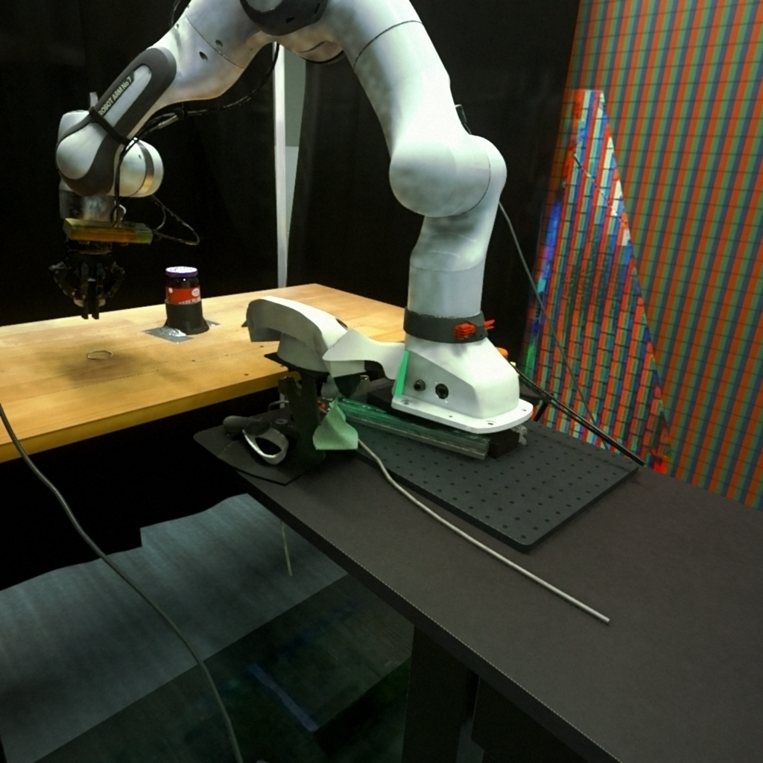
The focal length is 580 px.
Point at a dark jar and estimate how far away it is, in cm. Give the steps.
Pixel: (175, 292)
Edge pixels: (166, 289), (199, 289)
Apparent size = 199 - 166 = 33 px
Actual size ≈ 7.0 cm
Distance = focal length · actual size / apparent size = 580 · 7.0 / 33 = 123.0 cm
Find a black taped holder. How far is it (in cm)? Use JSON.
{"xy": [184, 321], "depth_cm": 129.2}
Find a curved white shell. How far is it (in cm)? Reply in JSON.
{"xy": [331, 339], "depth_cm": 70.9}
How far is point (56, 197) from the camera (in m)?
1.47
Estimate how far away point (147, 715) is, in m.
1.36
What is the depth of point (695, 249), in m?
1.32
